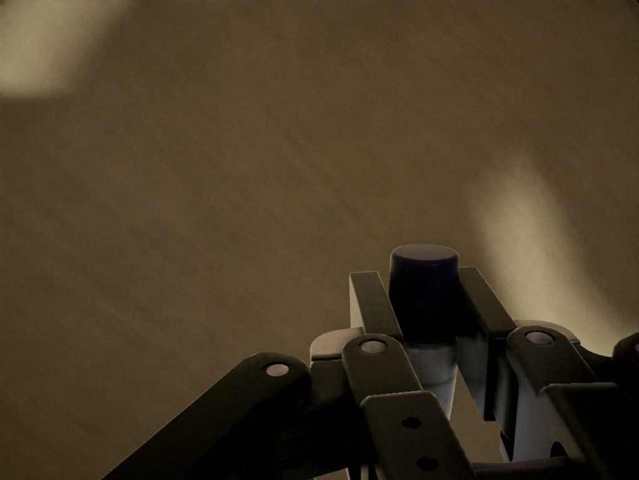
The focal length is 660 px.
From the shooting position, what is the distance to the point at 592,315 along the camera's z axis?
250mm

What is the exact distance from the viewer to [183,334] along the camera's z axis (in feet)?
0.803

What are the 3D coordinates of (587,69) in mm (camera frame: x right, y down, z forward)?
(90, -57, 222)

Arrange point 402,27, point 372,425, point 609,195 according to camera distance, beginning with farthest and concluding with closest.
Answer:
point 609,195 > point 402,27 > point 372,425

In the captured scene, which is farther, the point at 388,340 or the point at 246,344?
the point at 246,344

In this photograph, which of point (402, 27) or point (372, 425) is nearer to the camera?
point (372, 425)

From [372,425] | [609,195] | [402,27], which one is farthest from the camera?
[609,195]

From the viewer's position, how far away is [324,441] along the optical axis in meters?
0.120

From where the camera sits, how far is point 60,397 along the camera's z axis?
0.821ft

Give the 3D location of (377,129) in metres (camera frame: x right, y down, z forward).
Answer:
(0.020, -0.037, 0.225)

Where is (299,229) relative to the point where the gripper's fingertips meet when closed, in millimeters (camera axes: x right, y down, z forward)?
(-31, -21, 63)

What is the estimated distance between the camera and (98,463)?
26.0 cm

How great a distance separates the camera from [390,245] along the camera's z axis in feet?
0.780

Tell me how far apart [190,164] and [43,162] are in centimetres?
4.9

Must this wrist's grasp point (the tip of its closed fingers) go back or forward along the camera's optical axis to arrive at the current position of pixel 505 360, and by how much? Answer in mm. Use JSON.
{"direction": "back", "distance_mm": 41}

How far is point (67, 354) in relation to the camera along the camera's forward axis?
0.804 ft

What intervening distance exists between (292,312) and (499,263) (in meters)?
0.078

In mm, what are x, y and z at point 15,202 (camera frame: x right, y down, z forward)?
(-104, -13, 226)

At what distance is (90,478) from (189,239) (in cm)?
10.8

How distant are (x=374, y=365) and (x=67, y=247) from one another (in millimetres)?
152

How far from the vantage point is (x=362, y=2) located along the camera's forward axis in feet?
0.695

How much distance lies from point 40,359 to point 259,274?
0.088 metres

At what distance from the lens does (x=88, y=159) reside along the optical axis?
0.732ft

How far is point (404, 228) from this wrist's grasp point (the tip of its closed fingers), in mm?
68

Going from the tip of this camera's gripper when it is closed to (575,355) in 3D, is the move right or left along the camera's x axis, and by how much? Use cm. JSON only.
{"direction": "right", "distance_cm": 2.2}

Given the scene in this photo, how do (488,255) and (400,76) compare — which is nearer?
(400,76)

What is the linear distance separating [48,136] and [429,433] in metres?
0.177
